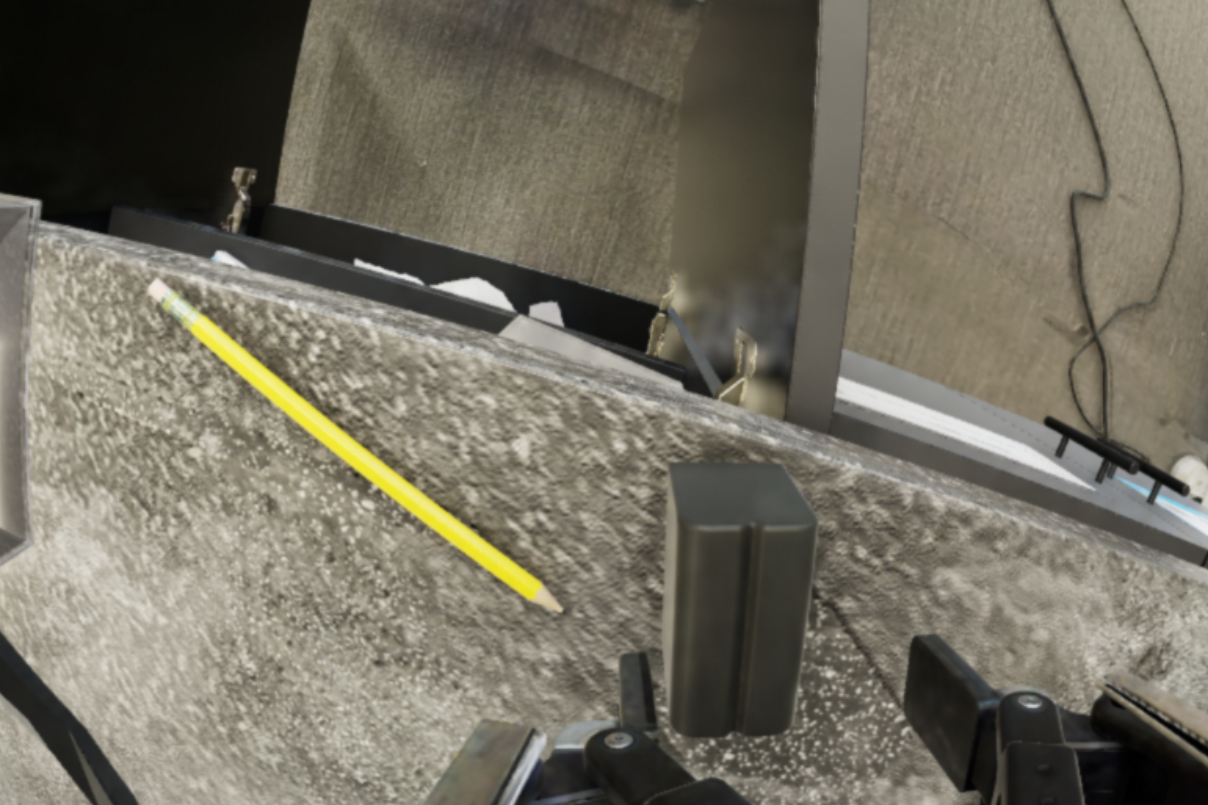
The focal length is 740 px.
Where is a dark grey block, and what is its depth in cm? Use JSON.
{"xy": [726, 547], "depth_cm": 18.8}
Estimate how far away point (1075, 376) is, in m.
1.08
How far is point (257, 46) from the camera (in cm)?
74.1
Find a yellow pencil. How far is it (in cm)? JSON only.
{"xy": [358, 461], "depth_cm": 23.5}
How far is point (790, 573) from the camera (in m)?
0.19
